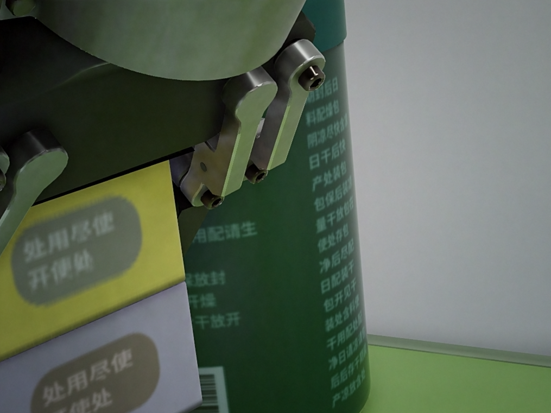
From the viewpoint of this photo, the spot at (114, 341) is 25.4 centimetres away.
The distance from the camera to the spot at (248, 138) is 23.2 centimetres.
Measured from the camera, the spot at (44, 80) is 17.8 centimetres away.
